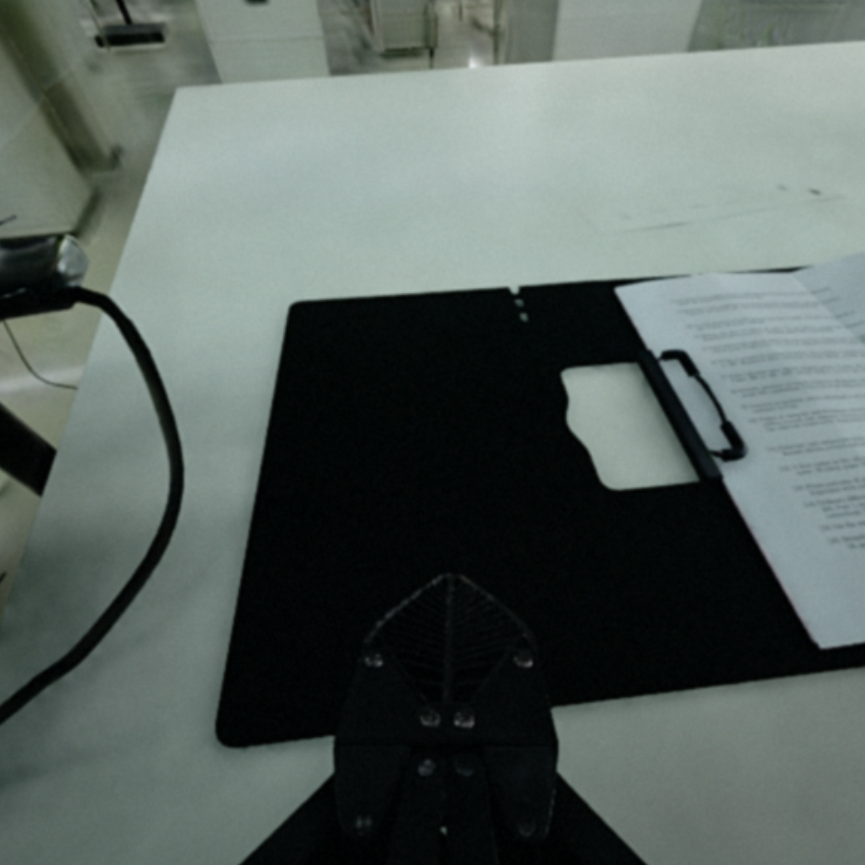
tool tip to the black clipboard folder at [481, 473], in tool frame
No need to be exact.

0.02 metres to the right / 0.02 metres up / 0.11 metres forward

Relative to where the hand is now, is the surface at [393, 484] left or right?

left

How far must the jaws travel forward to reach the level of the surface at [464, 254]? No need to be exact.

0.33 metres

How far from the tips of my gripper is the surface at [224, 327]? No need to be exact.

0.32 metres

Please estimate how far the surface at [393, 484] lies ahead of the gripper tips along its pointing axis. No need to be exact.

0.11 metres

How far do you have to raise or lower the gripper, in its own frame, to point straight at the surface at [393, 484]? No need to be exact.

0.01 metres up

For alignment with the surface at [464, 254], how should the TCP move across and up or down in its own frame? No need to be exact.

0.01 metres to the right / 0.17 metres up

